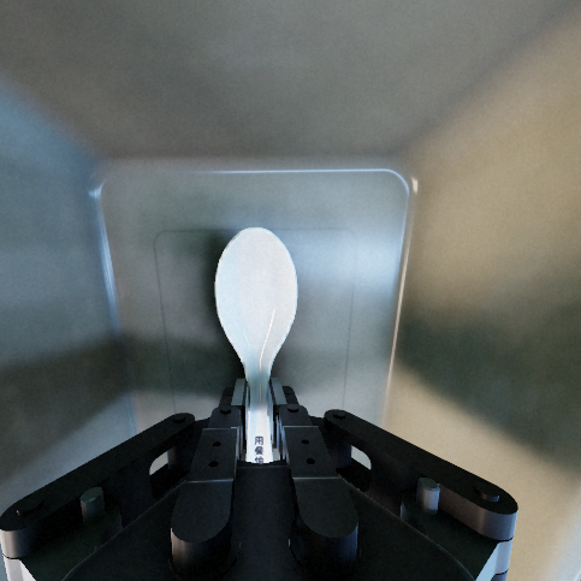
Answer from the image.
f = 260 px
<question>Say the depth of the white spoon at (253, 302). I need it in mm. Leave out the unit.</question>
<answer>137</answer>
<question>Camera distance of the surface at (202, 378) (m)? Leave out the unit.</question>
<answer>0.149</answer>
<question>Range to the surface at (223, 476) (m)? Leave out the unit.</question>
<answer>0.059</answer>
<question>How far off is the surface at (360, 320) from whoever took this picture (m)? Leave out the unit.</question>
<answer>0.158</answer>
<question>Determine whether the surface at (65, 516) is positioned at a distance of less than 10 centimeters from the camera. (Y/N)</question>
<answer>Y</answer>
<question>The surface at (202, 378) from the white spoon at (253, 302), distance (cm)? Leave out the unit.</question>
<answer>6.0</answer>
